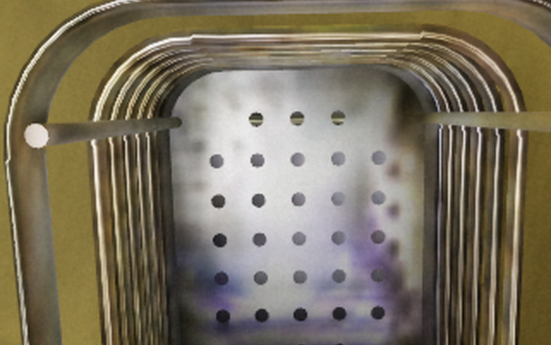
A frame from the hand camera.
Guess how far the surface at 239,84 is from the lens. (Unit: cm)
About 16.1 centimetres.

Tell which is farther away: the surface at 47,90 or the metal wire basket at pixel 272,229.
The metal wire basket at pixel 272,229.

So how far away from us is the surface at 515,7 in this picture? (Unit: cm)
About 7.2 centimetres.

Estimate, in the real 3D scene, the distance from the metal wire basket at pixel 272,229 to the surface at 543,193. (Unit: cm)
About 8.3 centimetres.

At what distance from the camera does the surface at 215,227 appear? (Unit: cm)
About 16.5 centimetres.

how far away is the surface at 98,108 from the surface at 515,7
(Unit: cm)
About 6.6 centimetres.

how far is the surface at 239,84 from the surface at 417,157 in real life
(Unit: cm)
About 5.3 centimetres.

